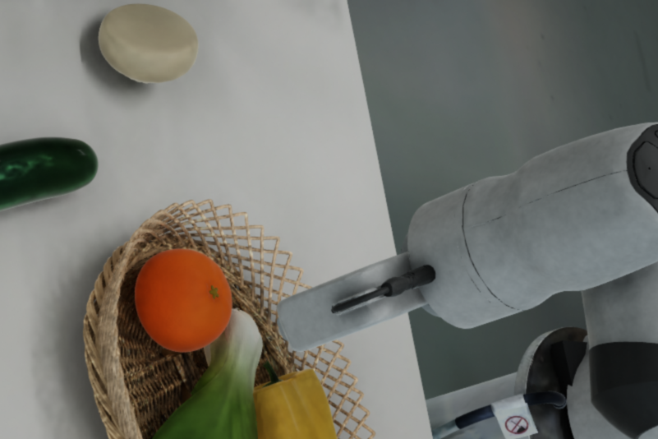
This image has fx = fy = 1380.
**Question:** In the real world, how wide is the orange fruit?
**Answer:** 7 cm

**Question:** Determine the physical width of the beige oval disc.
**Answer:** 8 cm

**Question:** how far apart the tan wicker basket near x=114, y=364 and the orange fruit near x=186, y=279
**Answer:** 9 cm

